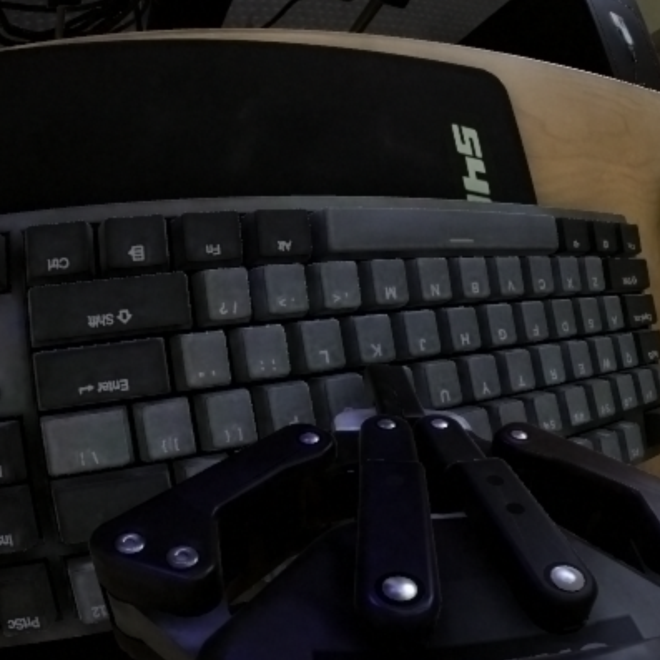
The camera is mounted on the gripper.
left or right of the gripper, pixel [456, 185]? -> The answer is right.
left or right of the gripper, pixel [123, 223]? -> The answer is left.
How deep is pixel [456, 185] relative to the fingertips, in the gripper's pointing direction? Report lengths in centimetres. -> Roughly 9.4cm ahead of the tips.
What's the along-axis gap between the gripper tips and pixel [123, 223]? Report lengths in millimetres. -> Close to 6mm.
